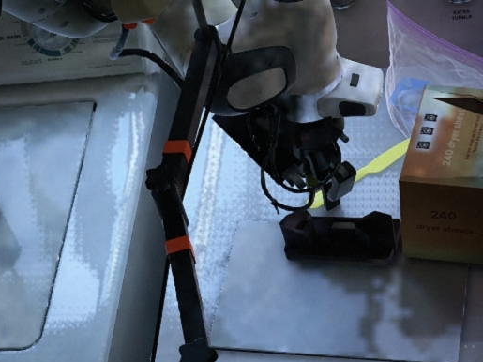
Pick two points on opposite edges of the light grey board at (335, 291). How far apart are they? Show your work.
Physical span ≈ 29.5 cm
Edges: (222, 284), (465, 300)
Span in pixels = √((465 - 222)² + (300 - 284)²) = 244 px
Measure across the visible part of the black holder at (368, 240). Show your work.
Physical span ≈ 14.2 cm
Edges: (283, 237), (399, 238)
Span in pixels = √((399 - 283)² + (238 - 237)²) = 116 px
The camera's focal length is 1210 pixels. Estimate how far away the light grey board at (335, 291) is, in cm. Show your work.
Distance = focal length × physical span / span in pixels = 1210 × 29.5 / 244 = 146.3 cm
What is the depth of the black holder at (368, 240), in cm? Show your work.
Distance = focal length × physical span / span in pixels = 1210 × 14.2 / 116 = 148.1 cm
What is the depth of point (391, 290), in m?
1.444
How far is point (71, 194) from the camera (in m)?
1.676
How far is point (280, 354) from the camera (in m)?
1.426
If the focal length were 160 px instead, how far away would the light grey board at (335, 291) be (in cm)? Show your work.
Distance = focal length × physical span / span in pixels = 160 × 29.5 / 244 = 19.3 cm
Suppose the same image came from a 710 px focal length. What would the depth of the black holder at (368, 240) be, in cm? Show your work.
Distance = focal length × physical span / span in pixels = 710 × 14.2 / 116 = 86.9 cm
